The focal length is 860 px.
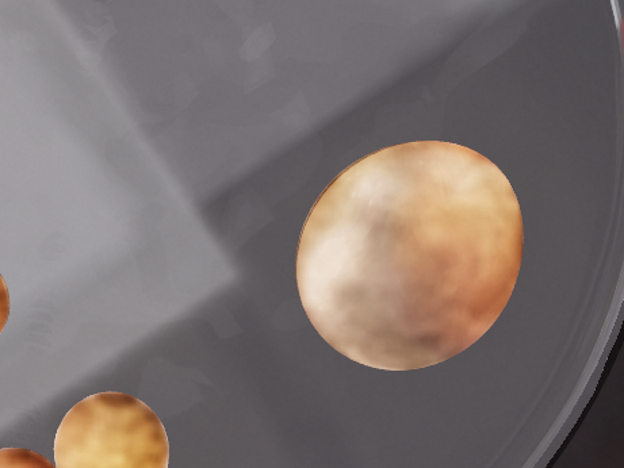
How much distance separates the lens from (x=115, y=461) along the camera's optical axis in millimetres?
284

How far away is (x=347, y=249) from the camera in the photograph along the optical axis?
29.6cm

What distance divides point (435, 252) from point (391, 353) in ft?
0.13

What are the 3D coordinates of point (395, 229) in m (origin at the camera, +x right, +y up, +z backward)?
(0.028, 0.002, -0.295)

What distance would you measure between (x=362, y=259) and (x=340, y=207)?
19 mm

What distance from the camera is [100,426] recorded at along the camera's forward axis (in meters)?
0.29

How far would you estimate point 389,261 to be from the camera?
296mm

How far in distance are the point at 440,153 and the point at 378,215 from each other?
3.0 cm

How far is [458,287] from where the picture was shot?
297 millimetres

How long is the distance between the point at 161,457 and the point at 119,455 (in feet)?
0.06

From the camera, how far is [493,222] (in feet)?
0.97

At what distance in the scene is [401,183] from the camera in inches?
11.63

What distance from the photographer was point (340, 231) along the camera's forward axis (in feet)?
0.97

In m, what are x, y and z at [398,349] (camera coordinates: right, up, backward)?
(0.030, -0.040, -0.301)

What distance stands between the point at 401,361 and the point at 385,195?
0.06 m

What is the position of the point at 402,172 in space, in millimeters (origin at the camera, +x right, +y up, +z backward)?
(31, 21, -296)

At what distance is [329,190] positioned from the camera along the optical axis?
302 mm
